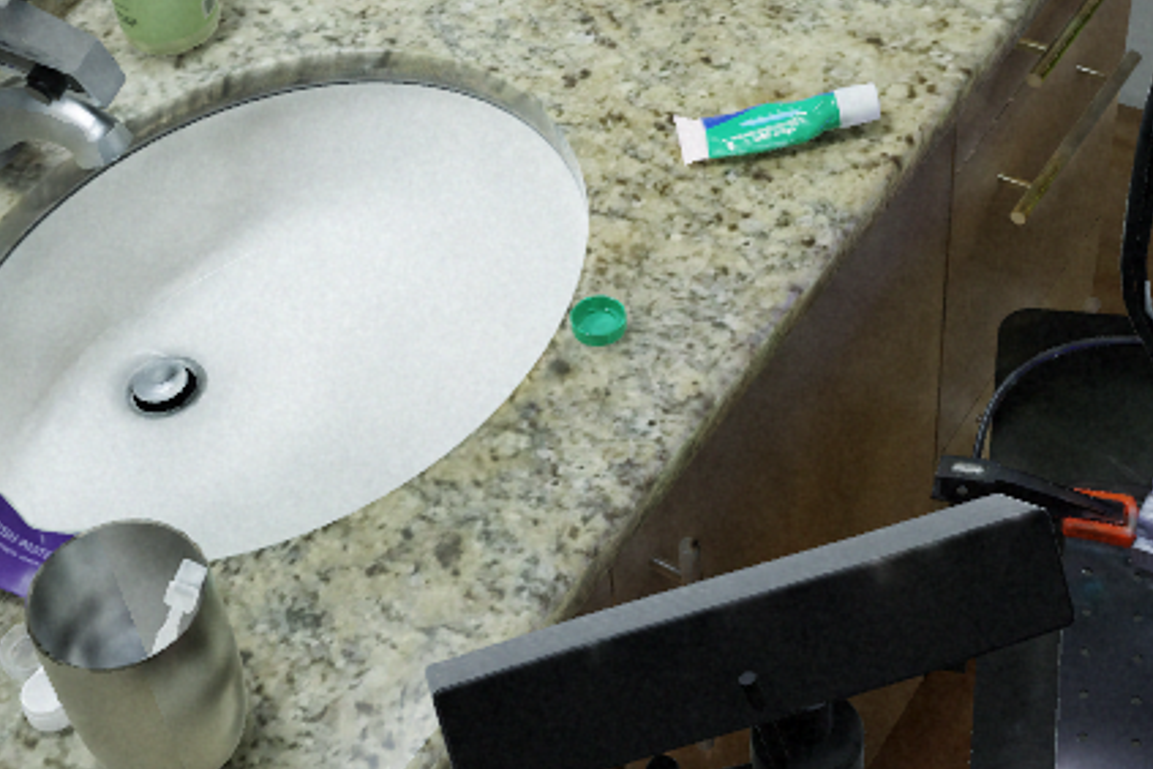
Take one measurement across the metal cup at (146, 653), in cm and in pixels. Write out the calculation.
True size ≈ 7.9 cm
Endpoints: (54, 693), (228, 619)
Size in pixels = √((228 − 54)² + (693 − 619)²) = 189 px
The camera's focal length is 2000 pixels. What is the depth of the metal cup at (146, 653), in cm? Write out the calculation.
Depth = focal length × true size / size in pixels = 2000 × 7.9 / 189 = 83.6 cm
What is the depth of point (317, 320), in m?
1.32
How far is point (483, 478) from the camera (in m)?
1.02
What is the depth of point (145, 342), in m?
1.34
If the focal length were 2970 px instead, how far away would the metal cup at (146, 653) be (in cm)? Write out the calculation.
Depth = focal length × true size / size in pixels = 2970 × 7.9 / 189 = 124.1 cm
